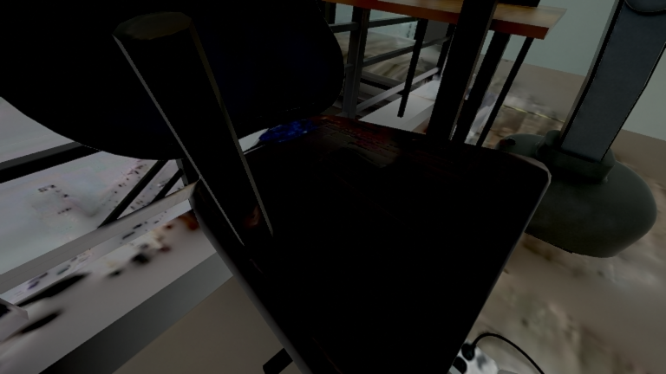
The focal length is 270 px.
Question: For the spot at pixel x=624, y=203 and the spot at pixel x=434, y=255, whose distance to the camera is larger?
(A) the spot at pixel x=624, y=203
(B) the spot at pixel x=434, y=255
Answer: (A) the spot at pixel x=624, y=203

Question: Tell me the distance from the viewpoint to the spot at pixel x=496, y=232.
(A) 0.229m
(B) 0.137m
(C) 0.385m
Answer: (C) 0.385m

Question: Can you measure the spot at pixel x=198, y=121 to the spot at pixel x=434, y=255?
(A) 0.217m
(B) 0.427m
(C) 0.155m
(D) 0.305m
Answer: (D) 0.305m

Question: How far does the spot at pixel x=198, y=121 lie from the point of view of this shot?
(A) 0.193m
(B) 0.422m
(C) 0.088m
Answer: (A) 0.193m

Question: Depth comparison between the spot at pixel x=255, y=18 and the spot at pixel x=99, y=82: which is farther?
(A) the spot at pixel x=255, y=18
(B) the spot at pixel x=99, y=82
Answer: (A) the spot at pixel x=255, y=18

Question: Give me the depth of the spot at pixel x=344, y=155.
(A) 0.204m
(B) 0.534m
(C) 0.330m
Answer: (B) 0.534m

